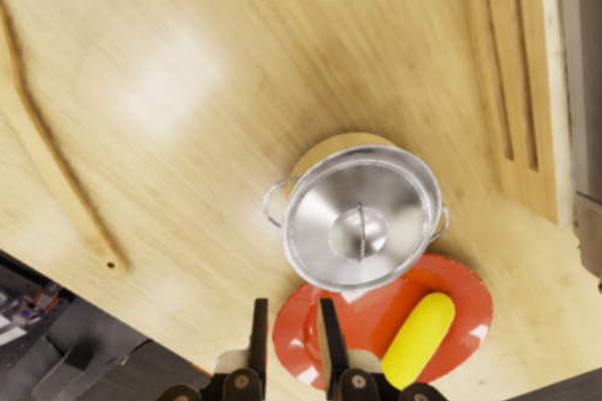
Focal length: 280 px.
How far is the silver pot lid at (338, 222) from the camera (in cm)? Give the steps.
Actual size ~ 11.9 cm
Endpoints: (280, 222), (433, 222)
Size in pixels = 433 - 280 = 153 px
Depth = focal length * actual size / size in pixels = 280 * 11.9 / 153 = 21.8 cm
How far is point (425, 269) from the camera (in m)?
0.29
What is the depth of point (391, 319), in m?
0.35
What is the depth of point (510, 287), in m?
0.33
